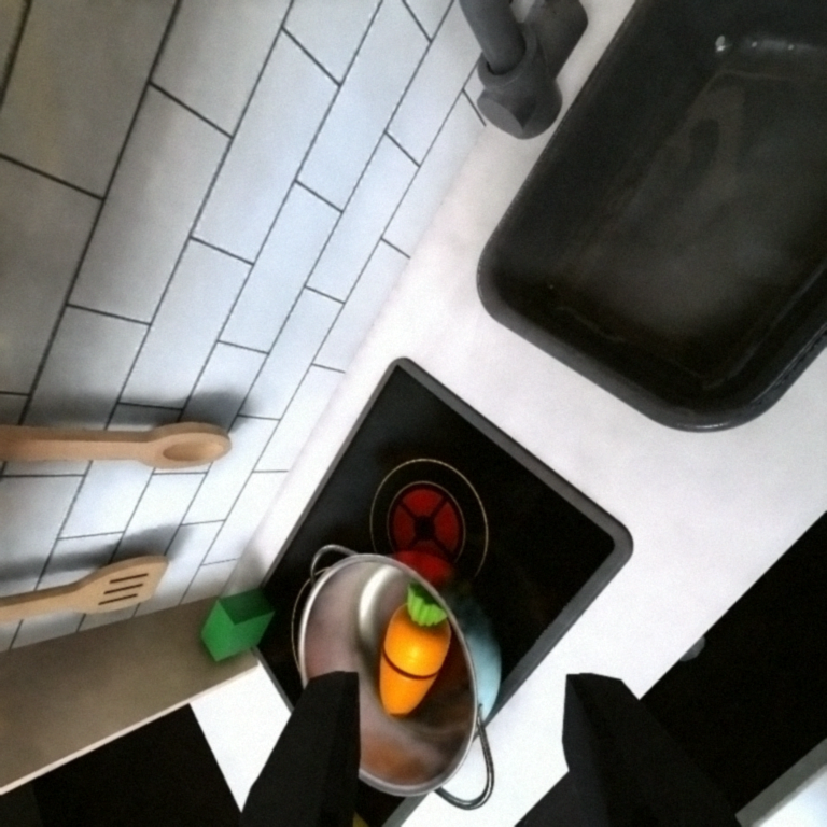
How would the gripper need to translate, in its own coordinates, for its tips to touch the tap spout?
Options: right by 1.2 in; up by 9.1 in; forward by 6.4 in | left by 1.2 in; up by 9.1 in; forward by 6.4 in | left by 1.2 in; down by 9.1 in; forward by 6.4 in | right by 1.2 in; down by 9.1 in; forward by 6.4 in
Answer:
right by 1.2 in; up by 9.1 in; forward by 6.4 in
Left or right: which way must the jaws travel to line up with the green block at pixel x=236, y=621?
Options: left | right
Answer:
left
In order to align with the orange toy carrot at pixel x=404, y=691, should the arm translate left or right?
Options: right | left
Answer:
left
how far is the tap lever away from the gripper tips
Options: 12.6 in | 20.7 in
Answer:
12.6 in
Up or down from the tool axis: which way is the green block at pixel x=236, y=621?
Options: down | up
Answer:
down
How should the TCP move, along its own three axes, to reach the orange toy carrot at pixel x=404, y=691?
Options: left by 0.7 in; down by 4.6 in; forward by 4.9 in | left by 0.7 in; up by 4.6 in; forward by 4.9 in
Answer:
left by 0.7 in; down by 4.6 in; forward by 4.9 in
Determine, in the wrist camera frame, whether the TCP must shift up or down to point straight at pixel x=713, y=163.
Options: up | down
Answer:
up
